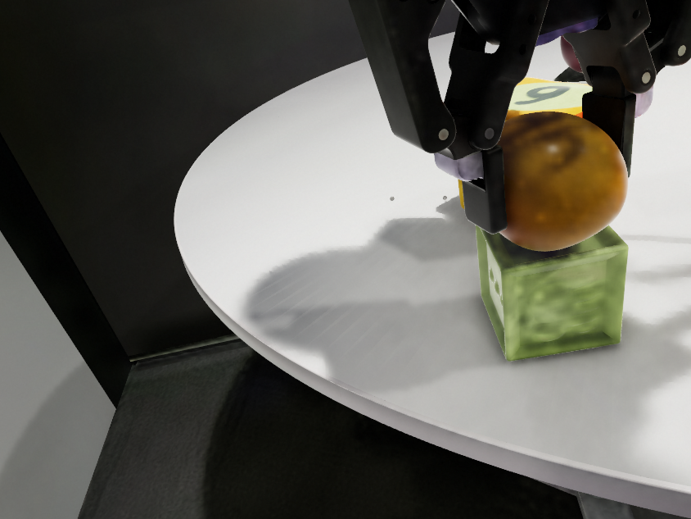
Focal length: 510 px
Need the camera-distance difference: the spot at x=52, y=512 minus the spot at x=690, y=93. In cm, please. No need to be exact. Answer: about 53 centimetres
Where along the depth axis is the spot at x=120, y=356, counting from the camera (cm)? No need to be exact. Answer: about 143 centimetres
Can you tell how far the spot at x=90, y=184 is from the camera (cm)? No need to be exact. Answer: about 119 centimetres
Quick check: how far is the spot at x=143, y=22 from the spot at x=52, y=512 (cm)? No need to be exact. Answer: about 99 centimetres
Camera distance of the spot at x=143, y=22 (cm)? No need to be exact. Answer: about 103 centimetres
How far back from the lens is the spot at x=363, y=498 (cm)? No need to be exact. Answer: about 100 centimetres
At what distance from the camera does the spot at x=111, y=502 appear (cm)? No need to be exact. Answer: about 111 centimetres
